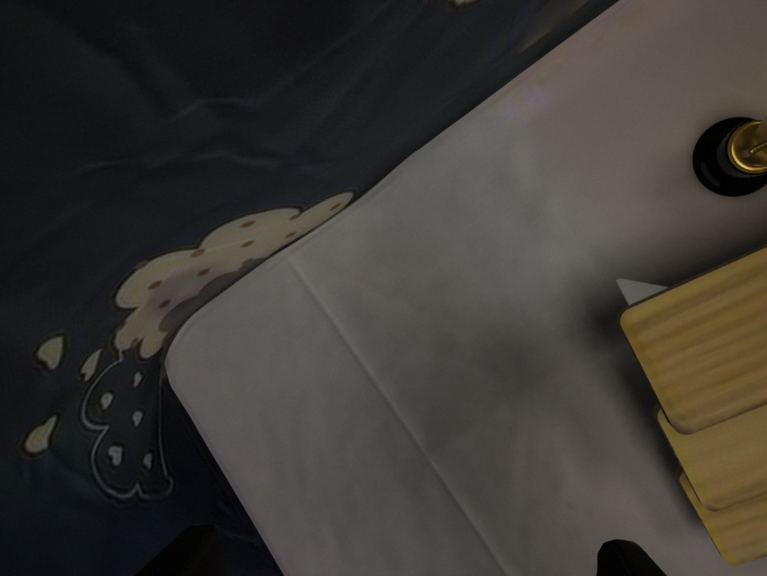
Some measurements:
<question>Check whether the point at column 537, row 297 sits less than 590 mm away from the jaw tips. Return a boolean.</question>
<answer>True</answer>
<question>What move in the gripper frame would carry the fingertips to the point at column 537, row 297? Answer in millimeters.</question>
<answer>It's 84 mm to the right, 97 mm down and 273 mm forward in the gripper's frame.</answer>
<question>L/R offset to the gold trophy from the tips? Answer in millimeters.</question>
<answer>Something like 178 mm to the right.</answer>
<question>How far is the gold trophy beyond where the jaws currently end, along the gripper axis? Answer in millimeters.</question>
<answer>Around 268 mm forward.</answer>
